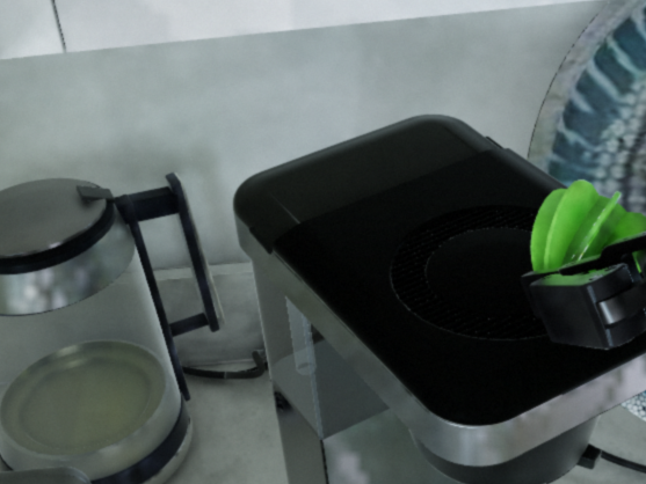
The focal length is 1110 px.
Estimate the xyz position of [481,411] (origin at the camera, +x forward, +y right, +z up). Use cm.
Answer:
(52.1, 7.4, -7.9)

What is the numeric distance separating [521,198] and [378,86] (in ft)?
1.046

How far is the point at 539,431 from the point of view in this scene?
53.9cm

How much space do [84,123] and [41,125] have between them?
0.037m

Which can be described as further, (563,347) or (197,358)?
(197,358)

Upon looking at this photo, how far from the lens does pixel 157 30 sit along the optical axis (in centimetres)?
51.5

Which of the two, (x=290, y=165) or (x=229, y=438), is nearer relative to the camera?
(x=290, y=165)

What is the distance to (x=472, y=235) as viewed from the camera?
0.629 metres

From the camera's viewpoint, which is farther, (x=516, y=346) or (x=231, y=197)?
(x=231, y=197)

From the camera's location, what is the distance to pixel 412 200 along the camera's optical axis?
0.662 meters

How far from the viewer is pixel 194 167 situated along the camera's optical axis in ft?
3.234

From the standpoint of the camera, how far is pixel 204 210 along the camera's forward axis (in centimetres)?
101.2

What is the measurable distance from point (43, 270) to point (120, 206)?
0.306ft

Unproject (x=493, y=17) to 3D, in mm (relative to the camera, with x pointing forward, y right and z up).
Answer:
(912, 141, 185)

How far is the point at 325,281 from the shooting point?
0.611 metres

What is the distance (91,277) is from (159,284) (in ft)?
0.625

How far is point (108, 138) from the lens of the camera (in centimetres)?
96.7
